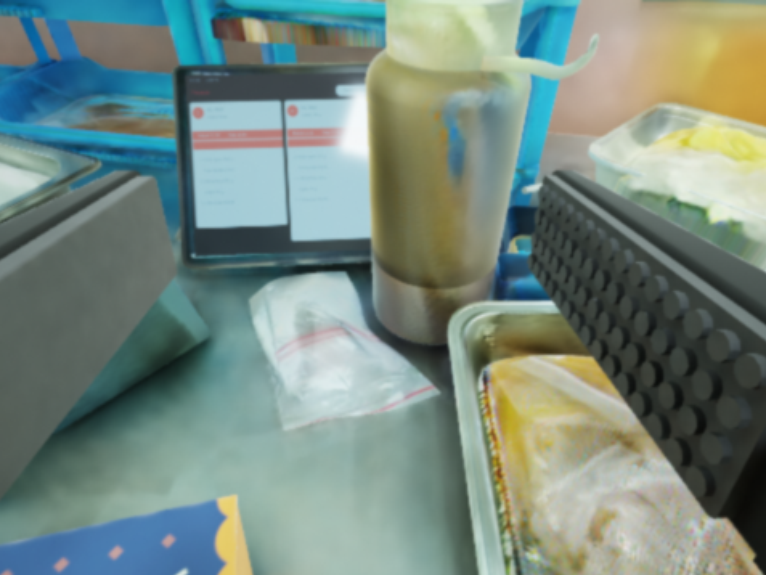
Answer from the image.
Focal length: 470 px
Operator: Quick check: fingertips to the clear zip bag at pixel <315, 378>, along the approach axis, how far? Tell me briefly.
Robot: Looks like 14.1 cm.
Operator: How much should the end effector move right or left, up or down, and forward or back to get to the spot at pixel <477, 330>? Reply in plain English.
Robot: To get to the spot at pixel <477, 330>: 7.0 cm right, 12.9 cm down and 14.8 cm forward.
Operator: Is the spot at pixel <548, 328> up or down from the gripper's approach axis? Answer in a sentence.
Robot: For pointing at the spot at pixel <548, 328>, the required vertical shift in the gripper's own frame is down.
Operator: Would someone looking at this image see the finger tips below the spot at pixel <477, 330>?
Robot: No.
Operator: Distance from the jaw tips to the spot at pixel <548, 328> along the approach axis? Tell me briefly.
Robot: Approx. 14.9 cm.
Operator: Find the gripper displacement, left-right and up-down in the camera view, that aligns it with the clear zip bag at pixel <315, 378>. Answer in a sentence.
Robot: The move is 3.4 cm left and 15.7 cm down.
